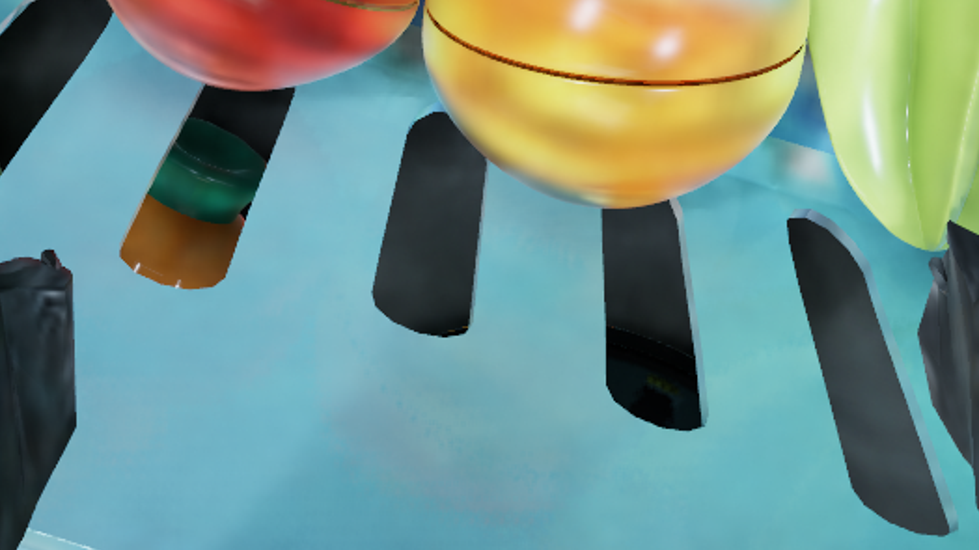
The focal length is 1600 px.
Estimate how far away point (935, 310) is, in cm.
12.5
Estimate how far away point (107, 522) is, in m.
0.16
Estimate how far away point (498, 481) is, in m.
0.18
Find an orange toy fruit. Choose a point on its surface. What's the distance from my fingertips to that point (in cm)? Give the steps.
Where the fingertips would meet: pixel (501, 288), depth ~ 12.8 cm
Orange toy fruit: pixel (649, 120), depth ~ 21.9 cm
Forward = object depth - fingertip depth = 21.9 - 12.8 = 9.1 cm
Right of the fingertips ~ 2.4 cm
Down from the fingertips ~ -1.2 cm
Straight-line distance = sqrt(forward**2 + right**2 + down**2) = sqrt(9.1**2 + 2.4**2 + (-1.2)**2) = 9.5 cm
